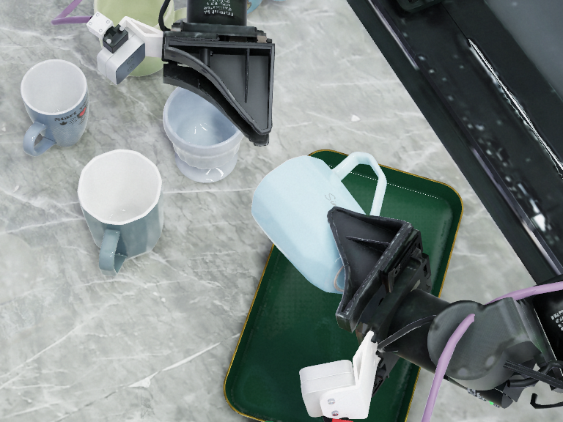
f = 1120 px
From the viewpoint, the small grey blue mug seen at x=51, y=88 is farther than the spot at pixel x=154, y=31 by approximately 18.8 cm.
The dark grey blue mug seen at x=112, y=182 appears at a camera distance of 116.0 cm.
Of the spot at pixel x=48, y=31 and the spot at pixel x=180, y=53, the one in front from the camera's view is the spot at pixel x=180, y=53.
